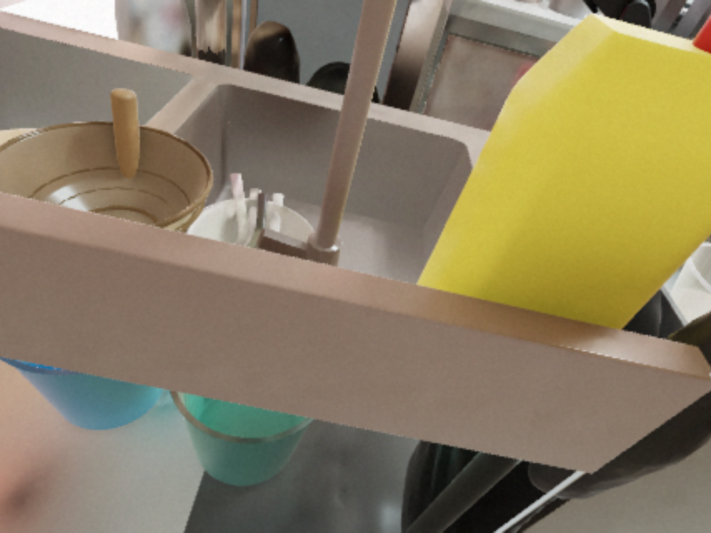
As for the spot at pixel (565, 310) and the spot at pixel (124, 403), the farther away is the spot at pixel (124, 403).
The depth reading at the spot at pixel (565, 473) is 45.7 cm.
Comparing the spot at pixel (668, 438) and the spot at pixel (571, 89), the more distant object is the spot at pixel (668, 438).
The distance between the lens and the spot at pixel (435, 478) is 78.9 cm.
